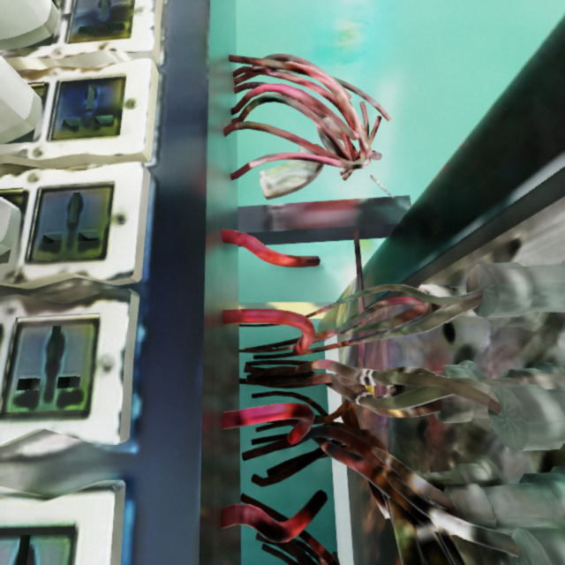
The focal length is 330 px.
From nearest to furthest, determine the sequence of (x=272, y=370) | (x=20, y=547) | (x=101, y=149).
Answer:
(x=20, y=547) → (x=101, y=149) → (x=272, y=370)

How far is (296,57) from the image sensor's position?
0.294 meters

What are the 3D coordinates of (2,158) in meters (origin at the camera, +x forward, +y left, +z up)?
(0.180, 0.154, 0.068)

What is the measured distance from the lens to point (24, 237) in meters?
0.161

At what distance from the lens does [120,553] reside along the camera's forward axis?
128 millimetres

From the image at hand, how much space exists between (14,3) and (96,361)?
7.93 inches

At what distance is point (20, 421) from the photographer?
0.450ft

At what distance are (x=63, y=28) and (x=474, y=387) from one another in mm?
284

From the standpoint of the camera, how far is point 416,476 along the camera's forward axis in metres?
0.128

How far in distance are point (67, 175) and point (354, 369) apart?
7.25 inches

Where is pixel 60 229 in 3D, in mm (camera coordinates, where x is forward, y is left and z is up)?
(162, 110, 26)

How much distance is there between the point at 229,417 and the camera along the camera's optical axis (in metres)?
0.176

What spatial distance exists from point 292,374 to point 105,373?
190 mm

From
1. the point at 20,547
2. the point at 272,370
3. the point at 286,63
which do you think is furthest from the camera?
the point at 272,370

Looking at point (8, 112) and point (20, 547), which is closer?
point (20, 547)

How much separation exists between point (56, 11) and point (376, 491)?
331 millimetres

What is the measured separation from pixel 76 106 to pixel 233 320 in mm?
149

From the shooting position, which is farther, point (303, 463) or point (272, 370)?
point (272, 370)

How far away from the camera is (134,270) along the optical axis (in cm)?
15.4

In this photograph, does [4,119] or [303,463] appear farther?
[303,463]

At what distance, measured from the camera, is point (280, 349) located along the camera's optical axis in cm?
29.3

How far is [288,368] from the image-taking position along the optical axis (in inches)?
11.82

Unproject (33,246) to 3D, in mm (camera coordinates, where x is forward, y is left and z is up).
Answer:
(160, 122, 18)
